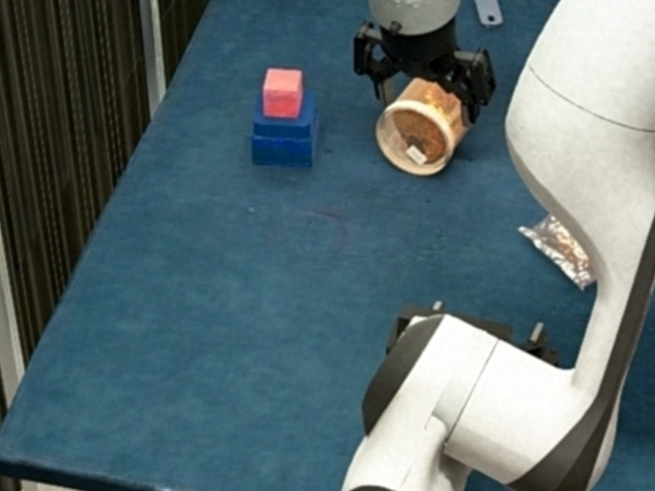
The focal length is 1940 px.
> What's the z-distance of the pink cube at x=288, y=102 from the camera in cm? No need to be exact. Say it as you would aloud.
Two hundred two centimetres
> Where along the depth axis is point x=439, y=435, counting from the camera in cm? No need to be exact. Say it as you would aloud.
One hundred forty-three centimetres
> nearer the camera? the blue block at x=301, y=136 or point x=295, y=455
Point x=295, y=455
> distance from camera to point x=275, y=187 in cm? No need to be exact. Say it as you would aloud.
Two hundred three centimetres
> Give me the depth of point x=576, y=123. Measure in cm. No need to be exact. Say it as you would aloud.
One hundred thirty-two centimetres
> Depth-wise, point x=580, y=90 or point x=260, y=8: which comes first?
Point x=580, y=90
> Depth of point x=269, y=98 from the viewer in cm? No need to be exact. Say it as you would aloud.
Two hundred two centimetres
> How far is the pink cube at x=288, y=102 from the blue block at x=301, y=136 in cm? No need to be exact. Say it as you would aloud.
Four centimetres
